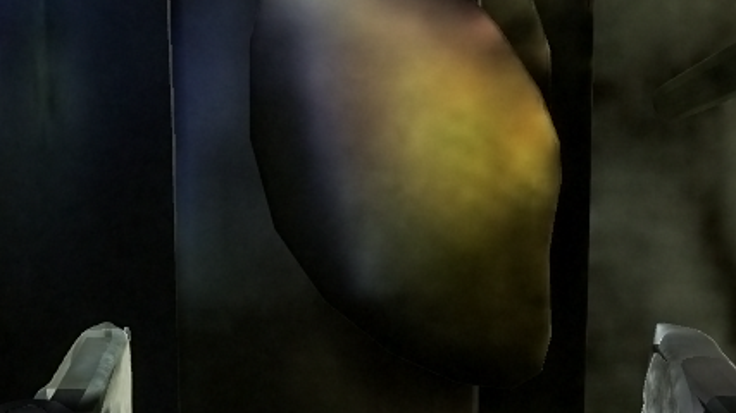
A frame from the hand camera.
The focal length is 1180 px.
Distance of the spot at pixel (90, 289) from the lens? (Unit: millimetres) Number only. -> 227
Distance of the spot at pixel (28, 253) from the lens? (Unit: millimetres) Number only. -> 199
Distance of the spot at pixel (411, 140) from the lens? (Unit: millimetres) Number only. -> 184
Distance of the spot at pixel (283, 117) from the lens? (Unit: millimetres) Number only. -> 187
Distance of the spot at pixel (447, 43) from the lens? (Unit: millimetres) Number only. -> 181
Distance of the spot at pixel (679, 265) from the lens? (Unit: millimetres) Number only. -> 312
